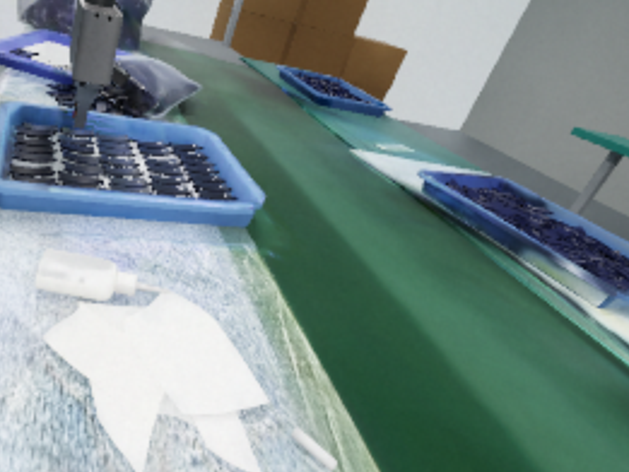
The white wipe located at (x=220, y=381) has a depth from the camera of 37 cm.
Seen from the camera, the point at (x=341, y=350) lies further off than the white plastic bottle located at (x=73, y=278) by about 14 cm.
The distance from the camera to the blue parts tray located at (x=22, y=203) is 42 cm.
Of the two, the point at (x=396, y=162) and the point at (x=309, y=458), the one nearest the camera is the point at (x=309, y=458).
